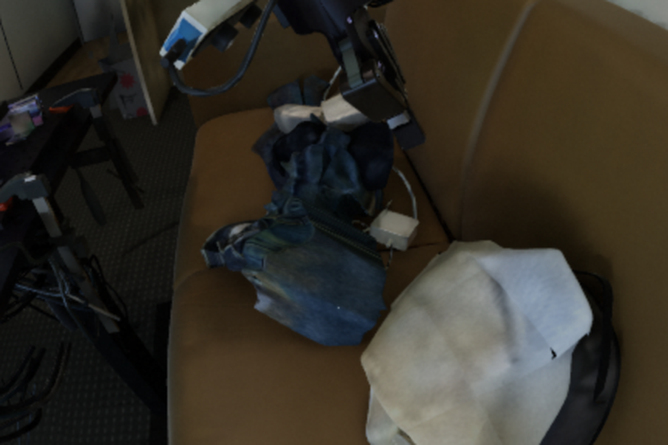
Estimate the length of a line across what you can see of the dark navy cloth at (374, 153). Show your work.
Physical size ≈ 11.8 cm
Edges: (364, 124), (385, 185)
Apparent size = √((385 - 364)² + (185 - 124)²) = 65 px
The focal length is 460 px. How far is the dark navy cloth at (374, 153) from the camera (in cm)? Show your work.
Distance = focal length × physical size / apparent size = 460 × 11.8 / 65 = 83.5 cm
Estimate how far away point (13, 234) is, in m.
0.395
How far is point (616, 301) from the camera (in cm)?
41.2
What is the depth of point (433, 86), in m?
0.842
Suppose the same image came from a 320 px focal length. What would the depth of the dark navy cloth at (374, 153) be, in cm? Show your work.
Distance = focal length × physical size / apparent size = 320 × 11.8 / 65 = 58.1 cm
